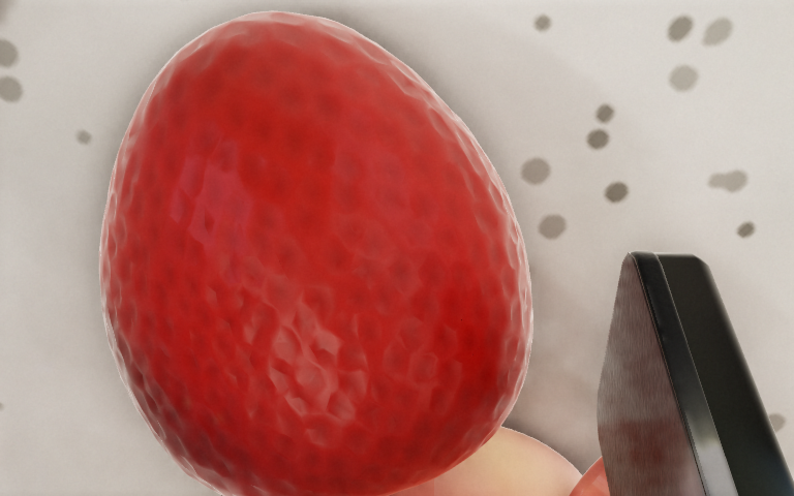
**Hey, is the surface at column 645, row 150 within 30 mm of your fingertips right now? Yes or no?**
No

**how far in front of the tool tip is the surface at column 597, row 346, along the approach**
17 mm

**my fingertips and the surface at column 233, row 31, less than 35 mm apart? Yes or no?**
Yes

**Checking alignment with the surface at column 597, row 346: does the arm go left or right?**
Right

